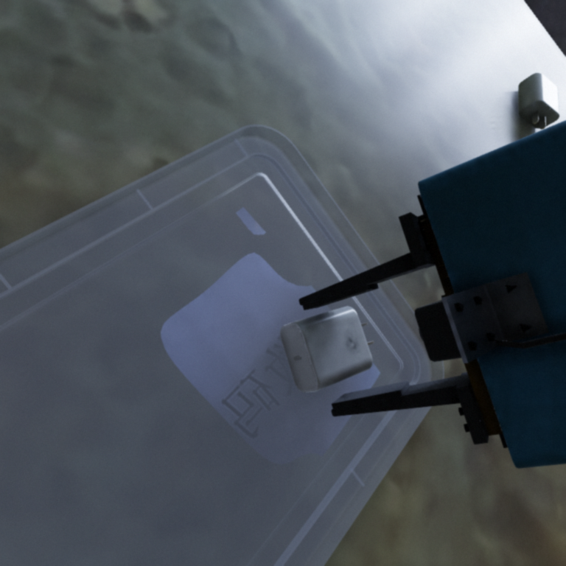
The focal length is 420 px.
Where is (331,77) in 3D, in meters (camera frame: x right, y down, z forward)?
(0.040, -0.170, 0.351)

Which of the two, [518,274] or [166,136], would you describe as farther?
[166,136]

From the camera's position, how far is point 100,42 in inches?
10.29

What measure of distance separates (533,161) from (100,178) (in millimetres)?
219

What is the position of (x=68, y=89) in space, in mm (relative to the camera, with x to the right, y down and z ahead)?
(-123, -112, 244)

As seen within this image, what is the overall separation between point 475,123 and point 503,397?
1.124 ft

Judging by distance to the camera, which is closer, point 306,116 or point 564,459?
point 564,459

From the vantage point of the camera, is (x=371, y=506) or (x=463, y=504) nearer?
(x=371, y=506)

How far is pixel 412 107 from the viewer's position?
1.288 feet

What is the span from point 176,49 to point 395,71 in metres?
0.21

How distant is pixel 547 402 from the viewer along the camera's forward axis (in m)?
0.18

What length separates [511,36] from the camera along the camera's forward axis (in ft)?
1.72

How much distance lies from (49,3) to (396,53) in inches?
11.59

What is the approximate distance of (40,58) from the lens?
0.24m

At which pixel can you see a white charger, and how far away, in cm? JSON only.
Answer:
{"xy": [338, 359], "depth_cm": 24.7}

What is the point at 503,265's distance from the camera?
0.19 m

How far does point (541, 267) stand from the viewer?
182mm

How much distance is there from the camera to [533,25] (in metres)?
0.56
